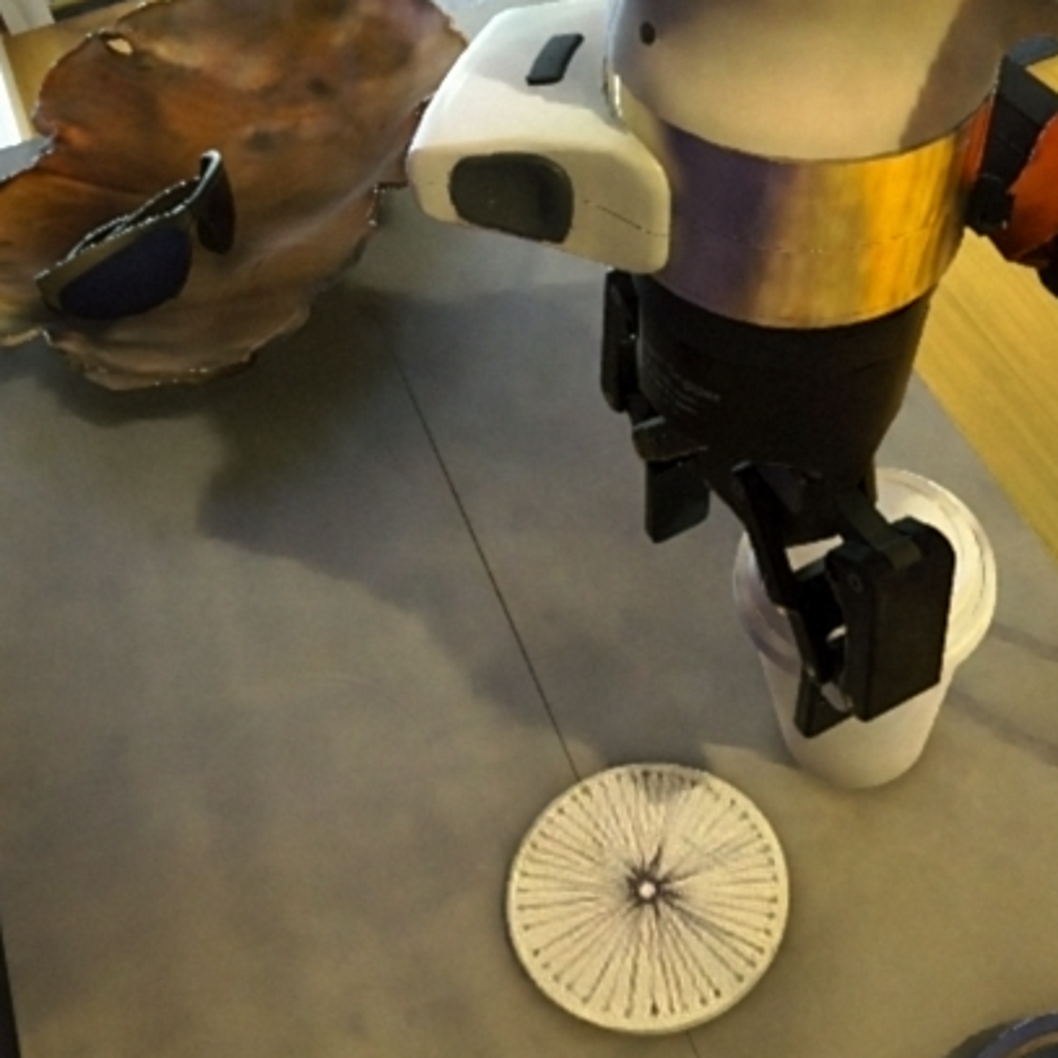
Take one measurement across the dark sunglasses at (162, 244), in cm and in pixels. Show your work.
True span: about 10.4 cm
Edges: (67, 312), (233, 195)
Apparent span = sqrt((233 - 67)^2 + (312 - 195)^2) = 203 px
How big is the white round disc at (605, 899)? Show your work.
True span: about 10.3 cm
Edges: (507, 899), (787, 899)
Apparent span = 787 - 507 = 280 px
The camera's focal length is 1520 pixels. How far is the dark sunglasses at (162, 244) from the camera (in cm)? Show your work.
Depth = focal length * true span / apparent span = 1520 * 10.4 / 203 = 77.9 cm
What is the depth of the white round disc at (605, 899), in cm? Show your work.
Depth = focal length * true span / apparent span = 1520 * 10.3 / 280 = 55.9 cm
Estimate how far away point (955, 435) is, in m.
0.694
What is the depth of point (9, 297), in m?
0.719
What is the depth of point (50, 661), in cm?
64.6
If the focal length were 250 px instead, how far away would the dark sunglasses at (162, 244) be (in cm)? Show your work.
Depth = focal length * true span / apparent span = 250 * 10.4 / 203 = 12.8 cm
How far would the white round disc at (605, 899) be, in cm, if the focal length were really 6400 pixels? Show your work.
Depth = focal length * true span / apparent span = 6400 * 10.3 / 280 = 235.4 cm
